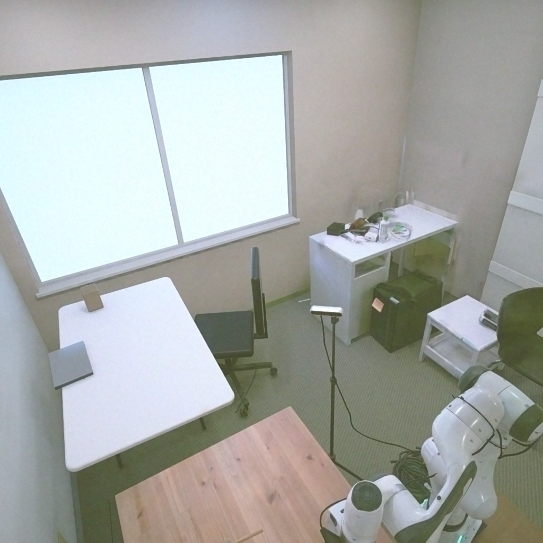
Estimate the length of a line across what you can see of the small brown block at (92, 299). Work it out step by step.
Actual span: about 15.9 cm
Opposite edges: (87, 285), (96, 310)
Apparent span = sqrt((96 - 87)^2 + (310 - 285)^2) = 27 px
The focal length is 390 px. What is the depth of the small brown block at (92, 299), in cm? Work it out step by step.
Depth = focal length * actual span / apparent span = 390 * 15.9 / 27 = 229.7 cm
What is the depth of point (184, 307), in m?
2.313
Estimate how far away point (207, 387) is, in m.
1.763
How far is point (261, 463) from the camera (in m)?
1.453
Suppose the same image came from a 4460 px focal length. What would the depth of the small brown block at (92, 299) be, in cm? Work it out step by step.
Depth = focal length * actual span / apparent span = 4460 * 15.9 / 27 = 2626.4 cm
